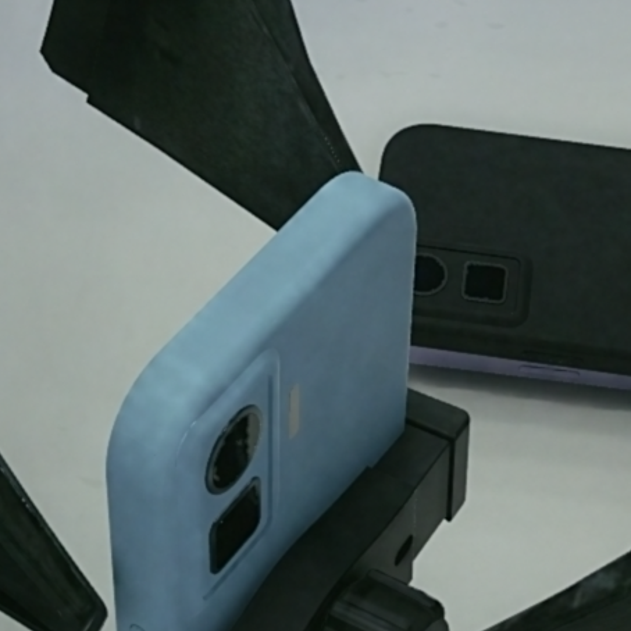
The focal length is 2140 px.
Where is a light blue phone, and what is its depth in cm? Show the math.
Position in the image: (195, 509)
Opposite edges: (114, 593), (416, 226)
Size in pixels = √((416 - 114)² + (593 - 226)²) = 475 px
True size ≈ 8.0 cm
Depth = focal length · true size / size in pixels = 2140 · 8.0 / 475 = 36.0 cm
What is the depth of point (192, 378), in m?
0.325
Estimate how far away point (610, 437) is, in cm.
62.4
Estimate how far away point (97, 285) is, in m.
0.661
